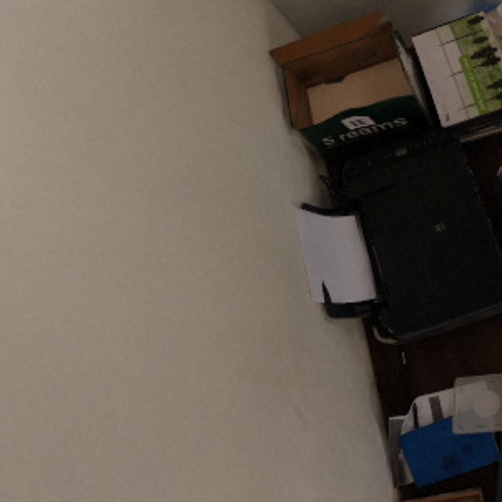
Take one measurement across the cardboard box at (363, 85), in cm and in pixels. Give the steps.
Physical size ~ 35.5 cm
Endpoints: (289, 112), (415, 67)
Apparent size = sqrt((415 - 289)**2 + (112 - 67)**2) = 134 px
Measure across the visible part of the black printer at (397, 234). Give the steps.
Physical size ~ 45.6 cm
Endpoints: (370, 153), (431, 335)
Apparent size = sqrt((431 - 370)**2 + (335 - 153)**2) = 192 px
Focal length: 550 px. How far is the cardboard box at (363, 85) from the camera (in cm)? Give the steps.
Distance from the camera = focal length * physical size / apparent size = 550 * 35.5 / 134 = 145.7 cm
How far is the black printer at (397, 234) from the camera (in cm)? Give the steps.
Distance from the camera = focal length * physical size / apparent size = 550 * 45.6 / 192 = 130.6 cm
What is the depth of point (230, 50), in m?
1.20
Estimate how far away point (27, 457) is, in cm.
42.5
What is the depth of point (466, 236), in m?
1.17
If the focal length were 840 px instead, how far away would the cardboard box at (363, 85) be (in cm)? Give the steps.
Distance from the camera = focal length * physical size / apparent size = 840 * 35.5 / 134 = 222.5 cm
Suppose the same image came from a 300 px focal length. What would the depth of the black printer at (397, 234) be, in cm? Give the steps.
Distance from the camera = focal length * physical size / apparent size = 300 * 45.6 / 192 = 71.2 cm
